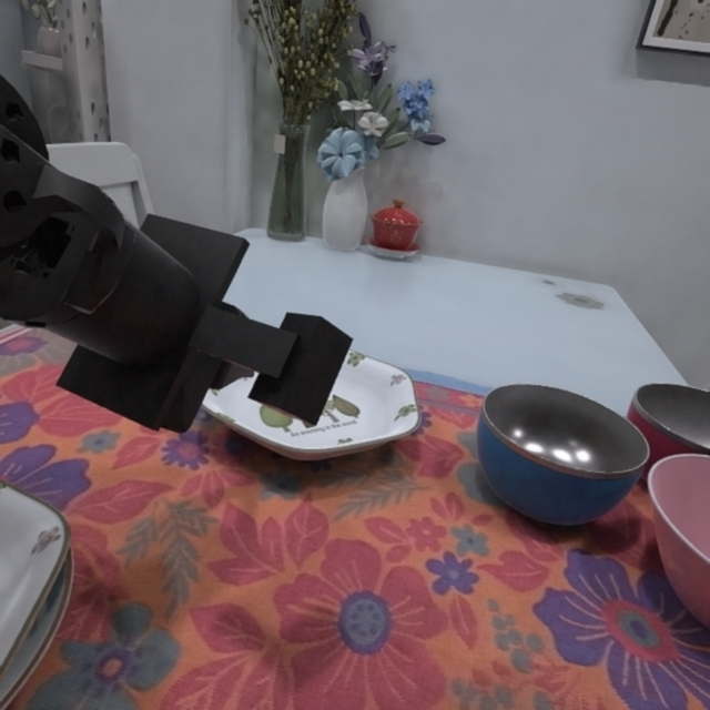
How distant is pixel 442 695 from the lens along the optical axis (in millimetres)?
263

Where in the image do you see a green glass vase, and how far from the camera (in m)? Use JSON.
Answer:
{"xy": [285, 196], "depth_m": 1.047}

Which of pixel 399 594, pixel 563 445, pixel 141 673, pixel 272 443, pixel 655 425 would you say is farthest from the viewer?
pixel 563 445

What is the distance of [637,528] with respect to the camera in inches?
15.58

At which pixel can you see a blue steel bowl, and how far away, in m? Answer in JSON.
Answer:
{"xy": [558, 449], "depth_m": 0.446}

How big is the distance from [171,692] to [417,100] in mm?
1013

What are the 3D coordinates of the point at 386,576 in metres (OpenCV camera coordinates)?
(0.020, 0.140, 0.325)

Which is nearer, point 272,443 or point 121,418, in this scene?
point 272,443

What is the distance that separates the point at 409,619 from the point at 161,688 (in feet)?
0.44

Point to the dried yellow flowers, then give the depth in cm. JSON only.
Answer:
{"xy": [313, 67], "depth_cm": 97.2}

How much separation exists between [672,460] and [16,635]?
0.40m

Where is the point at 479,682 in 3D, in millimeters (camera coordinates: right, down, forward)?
(66, 173, 271)

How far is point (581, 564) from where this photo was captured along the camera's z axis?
35.6 cm

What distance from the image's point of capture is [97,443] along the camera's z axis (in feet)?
1.33

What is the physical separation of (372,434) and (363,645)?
189 millimetres

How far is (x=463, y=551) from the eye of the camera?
0.35 metres

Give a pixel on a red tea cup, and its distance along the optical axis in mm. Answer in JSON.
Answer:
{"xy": [399, 236], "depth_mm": 1036}

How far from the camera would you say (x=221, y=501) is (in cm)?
36.7

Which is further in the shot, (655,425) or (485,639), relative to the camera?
(655,425)

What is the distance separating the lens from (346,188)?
103.1 cm

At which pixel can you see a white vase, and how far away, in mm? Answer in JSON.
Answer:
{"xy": [346, 221], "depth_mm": 1048}

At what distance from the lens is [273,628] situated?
28.4 cm

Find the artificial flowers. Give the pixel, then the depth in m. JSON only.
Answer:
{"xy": [342, 154], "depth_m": 0.989}
